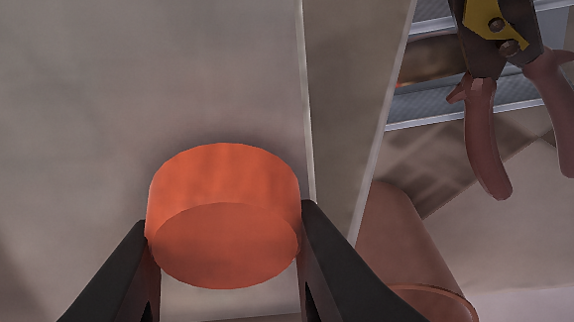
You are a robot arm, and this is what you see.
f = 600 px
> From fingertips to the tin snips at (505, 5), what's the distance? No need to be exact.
The gap is 24 cm.
